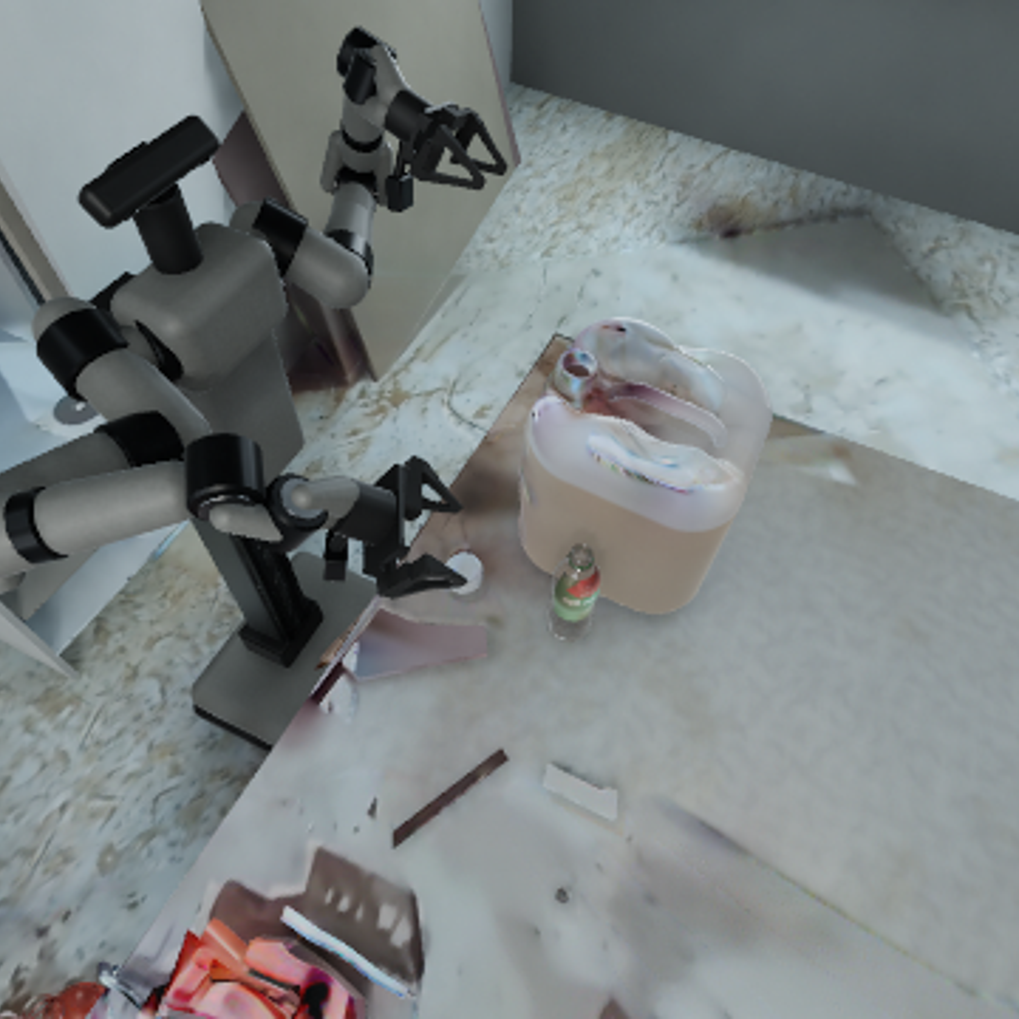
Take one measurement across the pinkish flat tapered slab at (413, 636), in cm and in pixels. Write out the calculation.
Real size ≈ 16.5 cm
Edge pixels: (351, 649), (473, 625)
Apparent size = sqrt((473 - 351)^2 + (649 - 625)^2) = 124 px
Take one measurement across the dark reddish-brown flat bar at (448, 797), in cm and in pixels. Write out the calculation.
Real size ≈ 16.4 cm
Edge pixels: (393, 840), (505, 753)
Apparent size = sqrt((505 - 393)^2 + (840 - 753)^2) = 142 px
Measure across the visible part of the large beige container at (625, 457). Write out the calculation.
Real size ≈ 27.1 cm
Edge pixels: (528, 416), (739, 506)
Apparent size = sqrt((739 - 528)^2 + (506 - 416)^2) = 229 px
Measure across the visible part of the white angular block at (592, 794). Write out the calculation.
Real size ≈ 9.3 cm
Edge pixels: (546, 772), (617, 807)
Apparent size = sqrt((617 - 546)^2 + (807 - 772)^2) = 79 px
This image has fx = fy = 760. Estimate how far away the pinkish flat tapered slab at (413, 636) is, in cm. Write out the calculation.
Depth = focal length * real size / apparent size = 760 * 16.5 / 124 = 101.1 cm
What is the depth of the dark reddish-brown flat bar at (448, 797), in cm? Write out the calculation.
Depth = focal length * real size / apparent size = 760 * 16.4 / 142 = 87.8 cm
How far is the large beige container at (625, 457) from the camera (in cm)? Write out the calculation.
Depth = focal length * real size / apparent size = 760 * 27.1 / 229 = 89.9 cm
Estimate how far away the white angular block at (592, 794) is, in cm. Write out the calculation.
Depth = focal length * real size / apparent size = 760 * 9.3 / 79 = 89.5 cm
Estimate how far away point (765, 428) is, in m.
0.950
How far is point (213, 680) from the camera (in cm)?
180.9
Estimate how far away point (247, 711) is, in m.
1.771
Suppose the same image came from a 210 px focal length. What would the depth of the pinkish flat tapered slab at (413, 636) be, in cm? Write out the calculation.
Depth = focal length * real size / apparent size = 210 * 16.5 / 124 = 27.9 cm
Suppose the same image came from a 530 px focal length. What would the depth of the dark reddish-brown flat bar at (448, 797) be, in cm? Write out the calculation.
Depth = focal length * real size / apparent size = 530 * 16.4 / 142 = 61.2 cm
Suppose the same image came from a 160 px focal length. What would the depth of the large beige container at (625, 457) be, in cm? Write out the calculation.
Depth = focal length * real size / apparent size = 160 * 27.1 / 229 = 18.9 cm
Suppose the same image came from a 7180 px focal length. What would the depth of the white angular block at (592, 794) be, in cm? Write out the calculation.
Depth = focal length * real size / apparent size = 7180 * 9.3 / 79 = 845.2 cm
